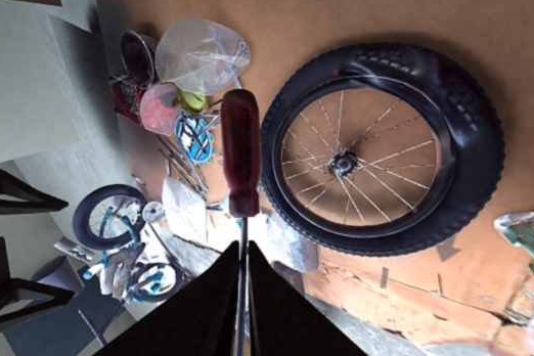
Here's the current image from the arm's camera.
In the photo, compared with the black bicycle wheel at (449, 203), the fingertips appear lower.
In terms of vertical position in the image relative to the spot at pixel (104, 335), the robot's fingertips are further up.
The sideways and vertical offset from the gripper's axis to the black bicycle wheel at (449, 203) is 33.3 cm to the right and 7.9 cm down.
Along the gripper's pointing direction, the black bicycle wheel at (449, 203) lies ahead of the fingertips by 21.2 cm.
